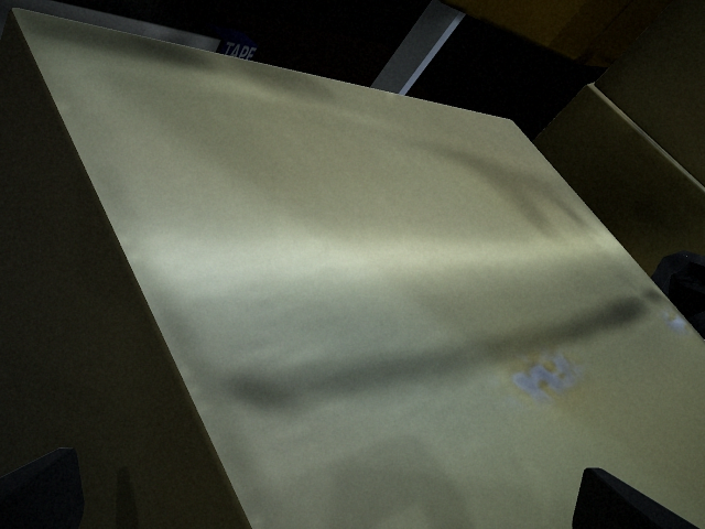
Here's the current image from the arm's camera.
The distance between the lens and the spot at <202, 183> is 15 centimetres.
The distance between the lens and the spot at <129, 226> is 13 centimetres.
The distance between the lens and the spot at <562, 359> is 20 centimetres.
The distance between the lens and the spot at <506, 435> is 16 centimetres.
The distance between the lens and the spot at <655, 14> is 70 centimetres.
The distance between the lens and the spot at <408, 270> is 18 centimetres.
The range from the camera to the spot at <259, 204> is 16 centimetres.
